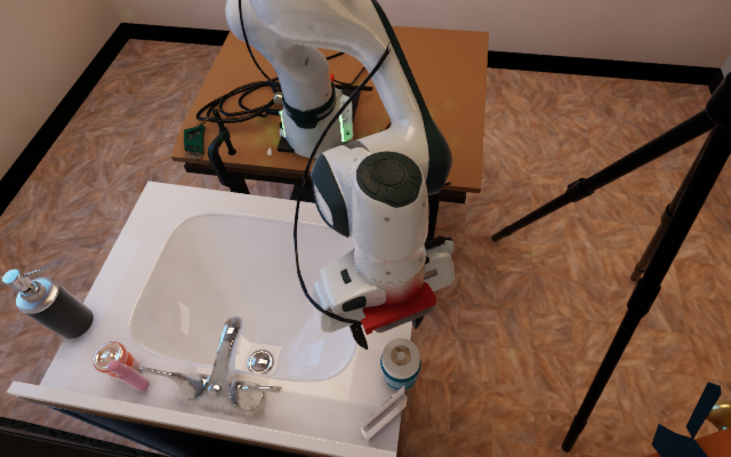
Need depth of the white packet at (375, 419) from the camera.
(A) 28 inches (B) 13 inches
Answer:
A
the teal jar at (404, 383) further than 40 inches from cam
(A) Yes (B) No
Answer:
B
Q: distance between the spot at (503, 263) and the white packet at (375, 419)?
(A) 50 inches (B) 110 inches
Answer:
A
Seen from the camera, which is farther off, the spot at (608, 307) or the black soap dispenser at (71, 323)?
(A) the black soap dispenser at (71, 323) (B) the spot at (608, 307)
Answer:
B
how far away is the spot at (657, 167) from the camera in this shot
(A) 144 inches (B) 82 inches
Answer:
B
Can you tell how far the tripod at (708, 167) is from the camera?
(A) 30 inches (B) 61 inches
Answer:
A
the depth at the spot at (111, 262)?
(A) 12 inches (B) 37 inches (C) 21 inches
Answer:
B
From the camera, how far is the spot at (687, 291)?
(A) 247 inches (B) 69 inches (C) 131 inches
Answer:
B
